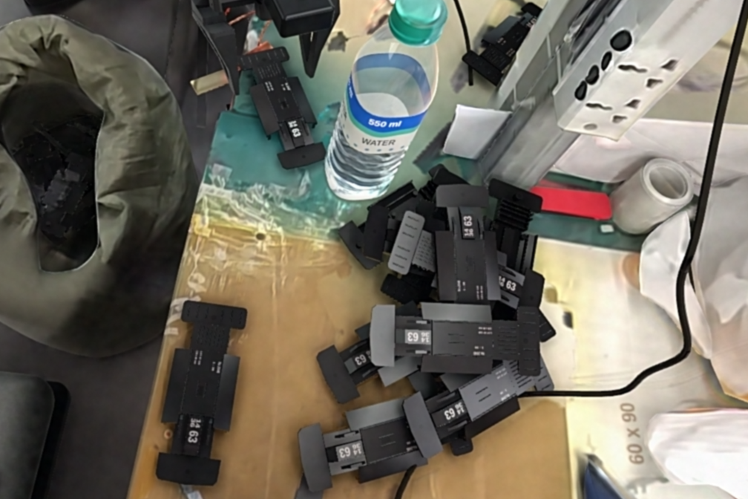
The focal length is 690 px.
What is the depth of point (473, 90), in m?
0.69
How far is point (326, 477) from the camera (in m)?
0.49
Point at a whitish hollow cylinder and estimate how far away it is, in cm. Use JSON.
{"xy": [637, 201], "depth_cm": 59.8}
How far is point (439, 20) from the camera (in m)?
0.43
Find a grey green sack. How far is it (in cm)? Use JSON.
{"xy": [87, 163], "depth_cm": 105.8}
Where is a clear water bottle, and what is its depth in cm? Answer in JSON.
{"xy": [403, 94], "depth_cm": 47.0}
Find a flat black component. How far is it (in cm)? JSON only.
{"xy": [198, 392], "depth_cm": 50.2}
